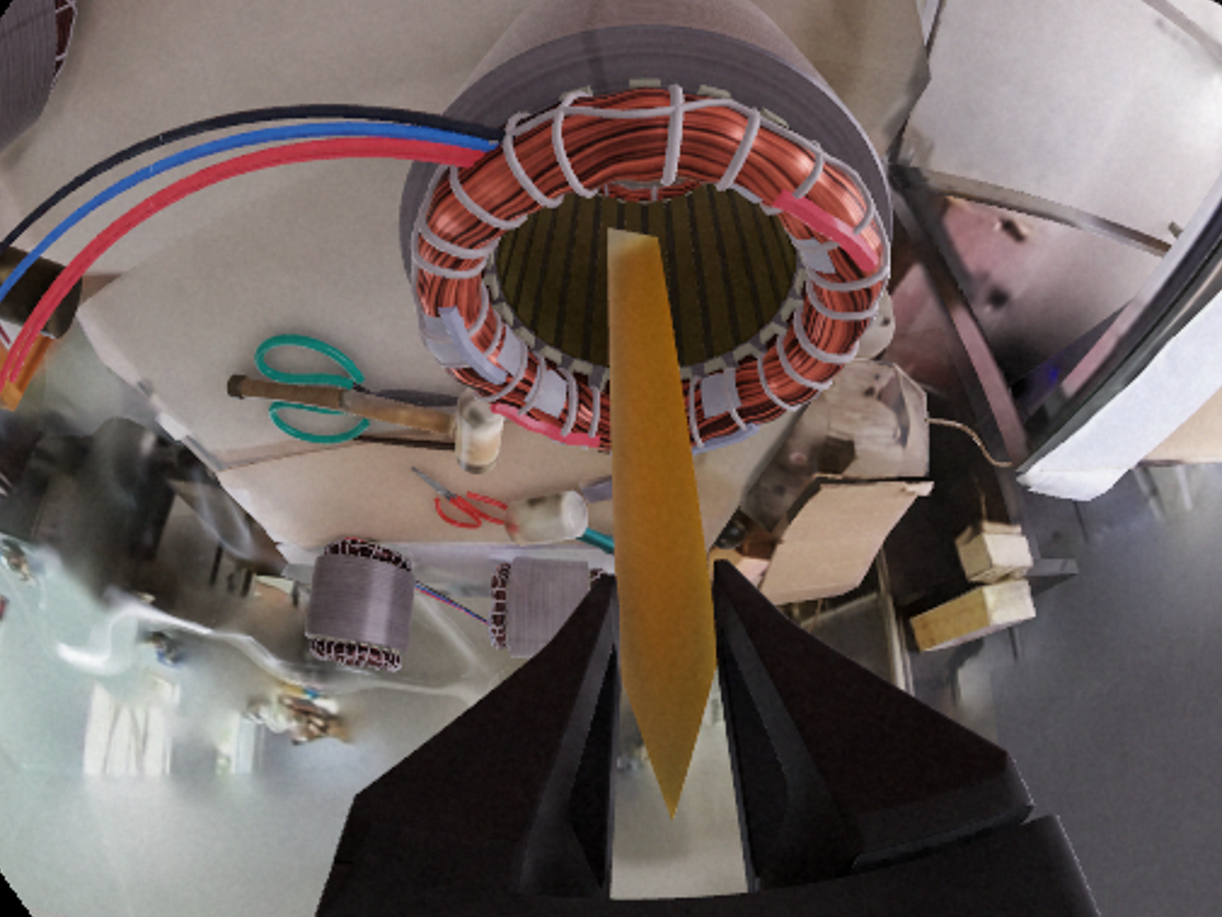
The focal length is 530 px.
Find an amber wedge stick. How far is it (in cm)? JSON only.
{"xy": [654, 402], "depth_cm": 13.5}
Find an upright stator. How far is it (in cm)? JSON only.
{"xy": [376, 598], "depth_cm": 65.5}
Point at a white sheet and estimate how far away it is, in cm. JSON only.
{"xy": [1208, 339], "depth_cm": 32.0}
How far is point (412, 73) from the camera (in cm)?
18.7
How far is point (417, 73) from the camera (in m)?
0.188
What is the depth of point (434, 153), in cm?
9.0
